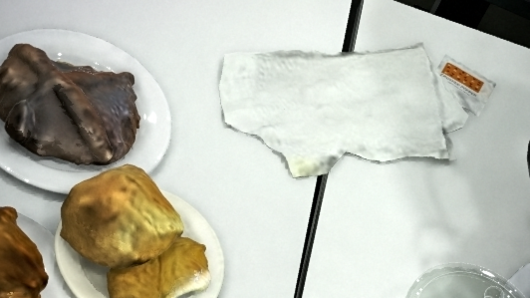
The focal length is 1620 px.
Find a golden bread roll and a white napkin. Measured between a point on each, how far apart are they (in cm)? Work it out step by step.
Golden bread roll: at (140, 215), depth ≈ 132.6 cm
White napkin: at (409, 113), depth ≈ 157.7 cm
Offset in the image plane ≈ 25.8 cm
Depth offset = 157.7 - 132.6 = 25.1 cm
Straight-line distance = sqrt(offset in the image plane^2 + depth offset^2) = sqrt(25.8^2 + 25.1^2) = 36.0 cm
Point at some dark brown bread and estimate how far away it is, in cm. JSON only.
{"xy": [44, 92], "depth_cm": 140.6}
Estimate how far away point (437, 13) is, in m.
2.198
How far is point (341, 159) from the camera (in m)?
1.522
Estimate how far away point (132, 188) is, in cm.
133.3
